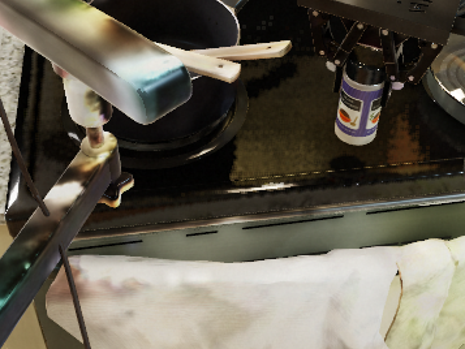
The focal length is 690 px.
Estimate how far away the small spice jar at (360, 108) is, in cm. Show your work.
Physical size ≈ 4.5 cm
Edge pixels: (338, 105), (380, 112)
Size in pixels = √((380 - 338)² + (112 - 105)²) = 43 px
Distance = focal length × physical size / size in pixels = 690 × 4.5 / 43 = 72.2 cm
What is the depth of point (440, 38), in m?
0.57
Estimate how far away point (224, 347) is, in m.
0.82
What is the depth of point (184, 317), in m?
0.78
